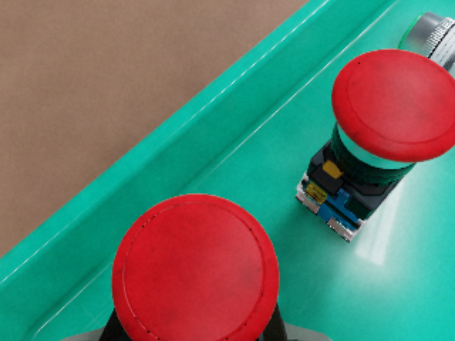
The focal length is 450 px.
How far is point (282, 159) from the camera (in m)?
0.210
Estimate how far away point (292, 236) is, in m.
0.191
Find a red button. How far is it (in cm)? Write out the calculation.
Location: (185, 255)
Edge pixels: (111, 280), (278, 280)
Span in the image = 278 - 111 = 167 px
Real span ≈ 3.8 cm
Depth = focal length · real span / span in the image = 450 · 3.8 / 167 = 10.2 cm
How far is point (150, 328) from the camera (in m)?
0.097
